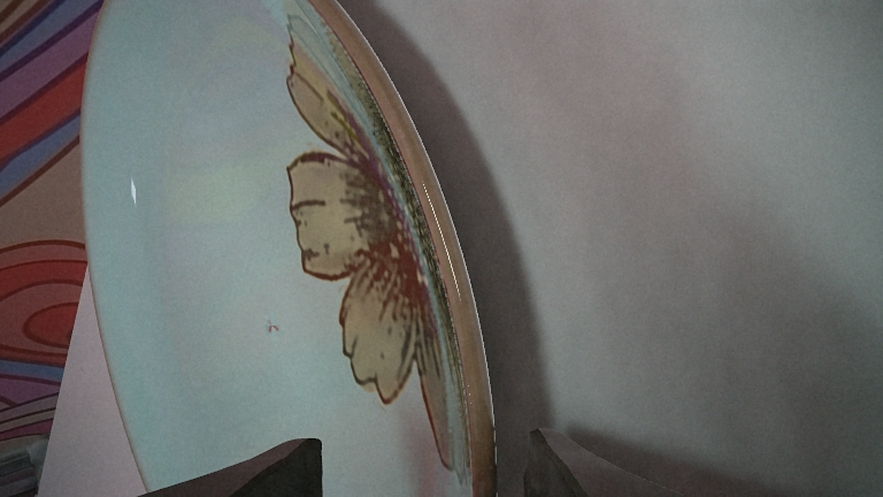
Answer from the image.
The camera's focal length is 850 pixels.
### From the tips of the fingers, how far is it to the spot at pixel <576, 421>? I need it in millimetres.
30

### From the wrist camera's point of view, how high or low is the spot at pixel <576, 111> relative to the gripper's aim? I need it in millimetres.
62 up

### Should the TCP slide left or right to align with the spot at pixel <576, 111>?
right

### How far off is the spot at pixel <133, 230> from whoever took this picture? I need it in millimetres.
280

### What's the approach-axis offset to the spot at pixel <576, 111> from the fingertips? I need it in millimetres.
12

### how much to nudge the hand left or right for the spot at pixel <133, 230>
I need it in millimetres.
98 left

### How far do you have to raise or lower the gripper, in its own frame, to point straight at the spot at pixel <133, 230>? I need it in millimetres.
5 up

